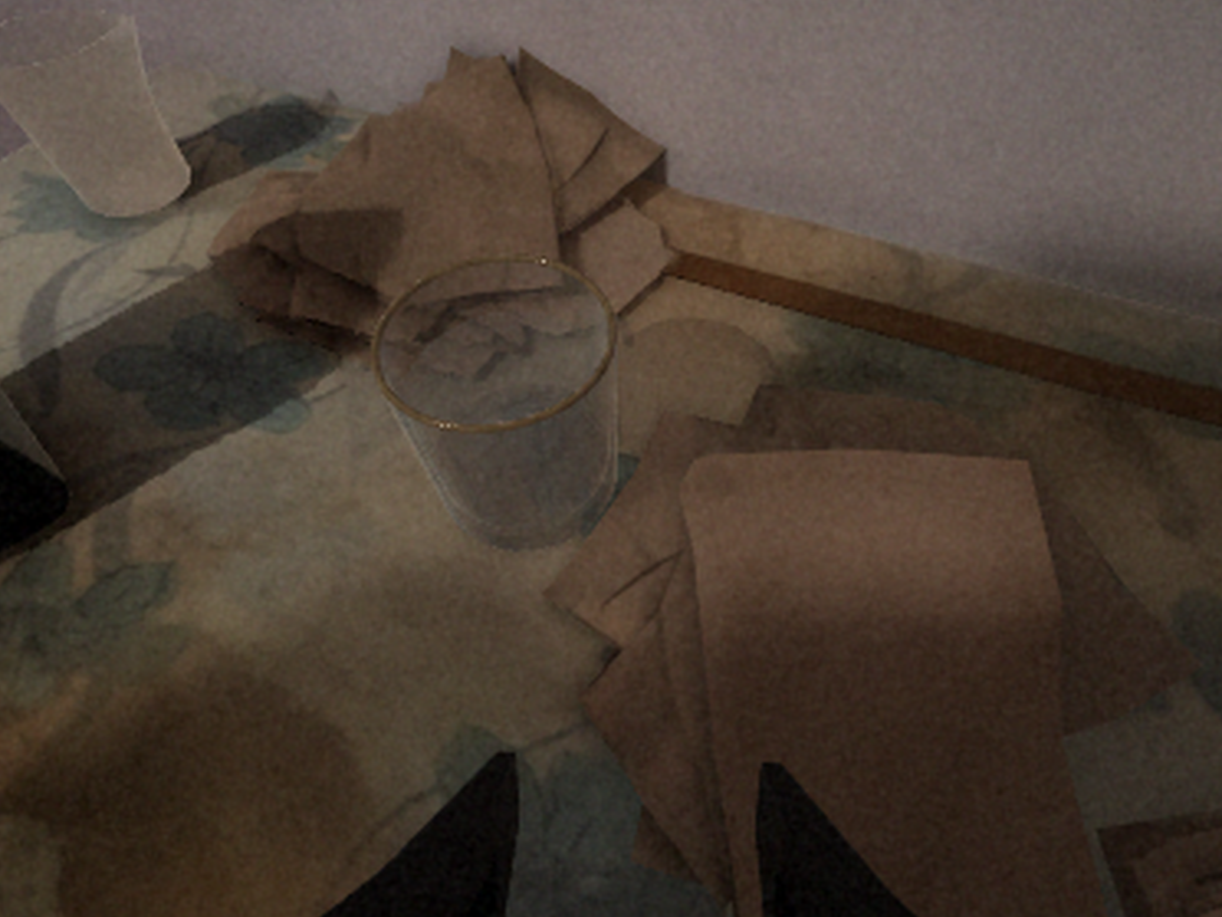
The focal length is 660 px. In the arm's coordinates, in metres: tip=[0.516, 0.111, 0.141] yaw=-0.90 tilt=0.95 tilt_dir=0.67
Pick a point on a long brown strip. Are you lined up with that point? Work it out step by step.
Long brown strip: at (1187, 392)
Spot straight below the gripper: (640, 857)
Offset right in the image ≈ 0.268 m
Offset up in the image ≈ 0.209 m
Image right, in the arm's axes = (cos(yaw), sin(yaw)) = (cos(-0.90), sin(-0.90)) = (0.622, -0.783)
Image up, in the arm's axes = (-sin(yaw), cos(yaw)) = (0.783, 0.622)
Move = offset right * image right + offset up * image up = 0.268 * (0.622, -0.783) + 0.209 * (0.783, 0.622) = (0.330, -0.080) m
Goal = tip + move = (0.516, 0.111) + (0.330, -0.080) = (0.846, 0.031) m
Length of the move = sqrt(0.330^2 + (-0.080)^2) = 0.340 m
Lined up (within 0.02 m)? 0.340 >= 0.02, so no
